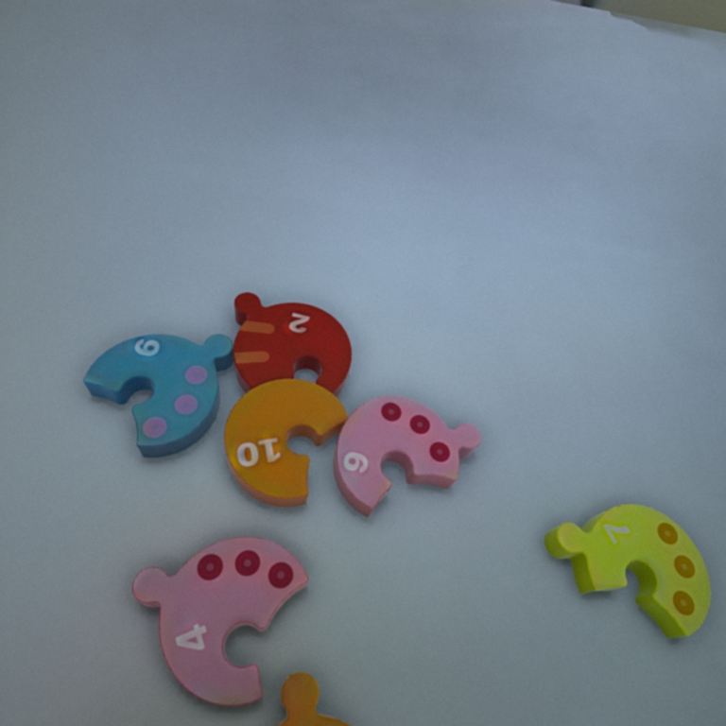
Operator: How much deeper does point (196, 407) sit in the image than point (256, 604)?
A) 0.020m
B) 0.031m
Robot: B
Operator: Estimate the camera's range to point (417, 480).
A) 0.403m
B) 0.221m
Robot: B
Operator: how far apart point (421, 466) and point (417, 480)
Robot: 0.008m
Operator: depth from camera for point (193, 429)
A) 0.209m
B) 0.428m
Robot: A
Operator: Tell me if point (616, 579) is nearer to the camera than 0.3m.
A) Yes
B) No
Robot: A
Operator: how far apart point (616, 579) and point (256, 604)
A) 0.293m
B) 0.134m
Robot: B
Operator: How far off is point (319, 439) from whoever took this picture?
A) 0.042m
B) 0.219m
C) 0.072m
D) 0.126m
Robot: B
